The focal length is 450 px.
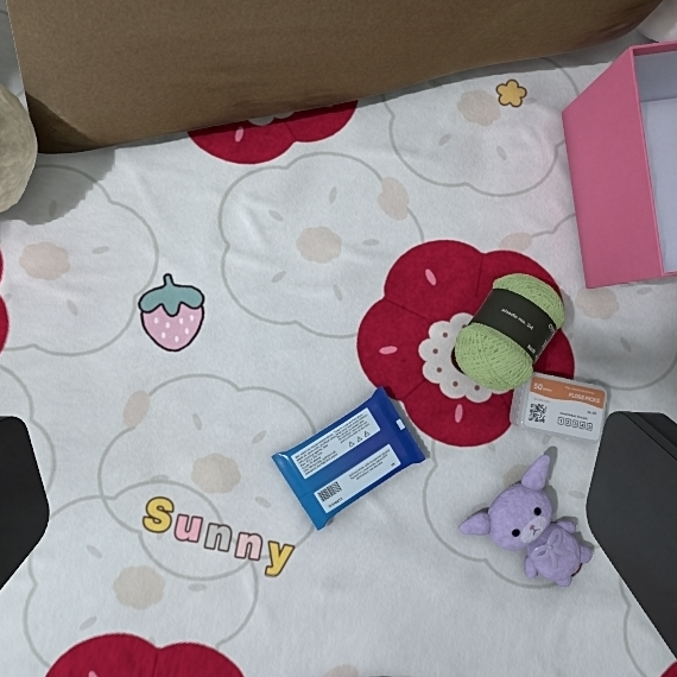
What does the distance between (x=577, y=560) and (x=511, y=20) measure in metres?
0.507

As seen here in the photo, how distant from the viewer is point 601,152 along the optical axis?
427mm

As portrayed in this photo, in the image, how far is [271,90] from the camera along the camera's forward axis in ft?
1.405

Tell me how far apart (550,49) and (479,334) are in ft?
0.974

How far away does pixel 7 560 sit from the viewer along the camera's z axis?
0.213 ft

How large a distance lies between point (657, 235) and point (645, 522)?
1.328ft

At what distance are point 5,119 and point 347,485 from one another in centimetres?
44.6

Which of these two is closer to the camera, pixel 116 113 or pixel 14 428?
pixel 14 428

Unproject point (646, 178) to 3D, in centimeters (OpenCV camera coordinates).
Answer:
(26.0, -13.5, 37.5)

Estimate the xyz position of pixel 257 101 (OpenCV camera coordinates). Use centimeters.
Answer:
(-7.9, -23.2, 43.6)

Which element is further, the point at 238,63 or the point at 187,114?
the point at 187,114

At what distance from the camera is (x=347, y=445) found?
17.54 inches

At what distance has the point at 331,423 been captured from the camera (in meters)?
0.459

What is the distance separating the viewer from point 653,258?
0.381m

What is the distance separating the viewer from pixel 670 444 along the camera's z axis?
5.6cm

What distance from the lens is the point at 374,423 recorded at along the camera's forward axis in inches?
17.66

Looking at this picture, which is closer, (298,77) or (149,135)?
(298,77)
